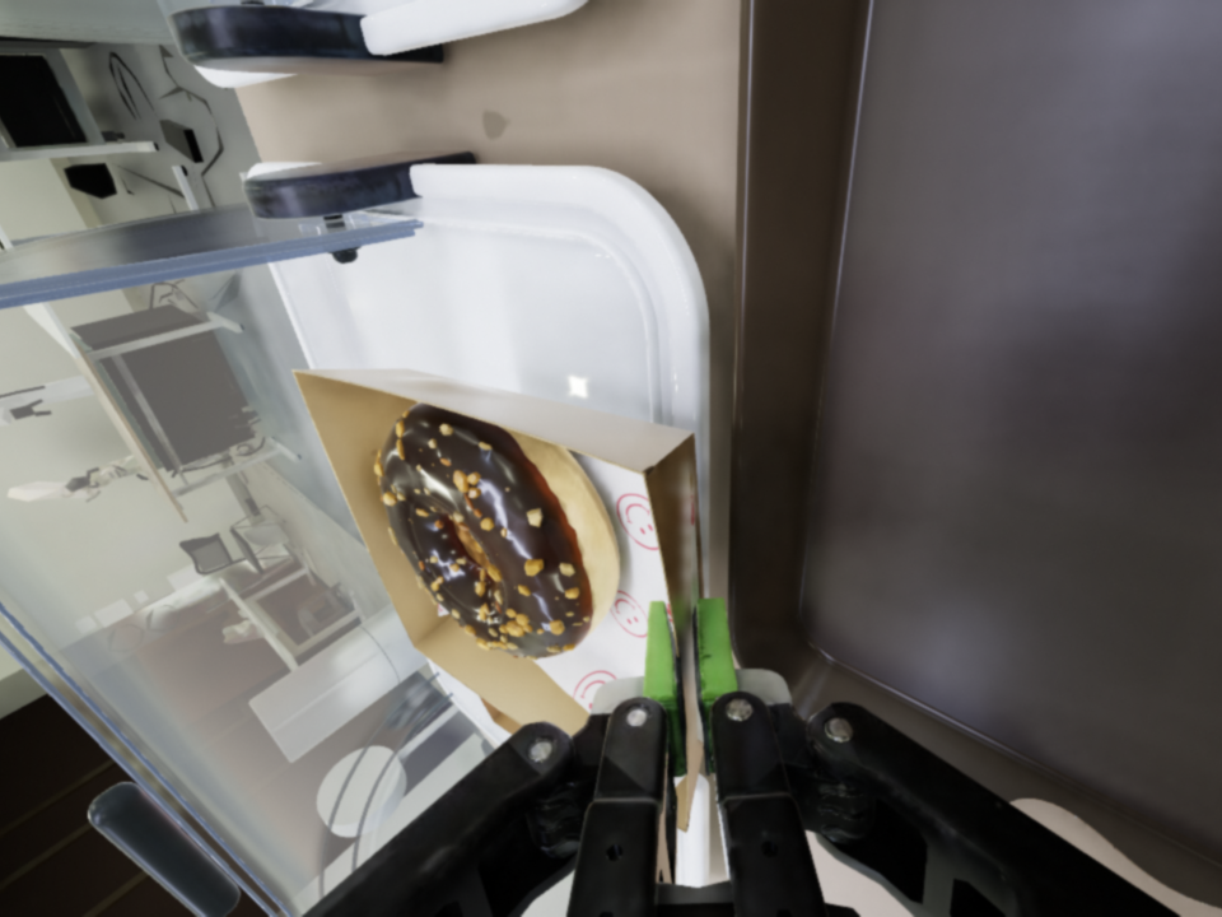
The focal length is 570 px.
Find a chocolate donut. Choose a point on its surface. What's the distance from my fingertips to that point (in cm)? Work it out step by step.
Where the fingertips would meet: at (686, 631), depth ≈ 15.8 cm
Chocolate donut: at (536, 559), depth ≈ 15.3 cm
Forward = object depth − fingertip depth = 15.3 − 15.8 = -0.5 cm
Right of the fingertips ≈ -4.1 cm
Down from the fingertips ≈ -2.1 cm
Distance = √(forward² + right² + down²) = √((-0.5)² + (-4.1)² + (-2.1)²) = 4.6 cm
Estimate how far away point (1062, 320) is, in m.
0.124
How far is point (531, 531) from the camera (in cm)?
15.1
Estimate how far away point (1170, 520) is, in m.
0.128
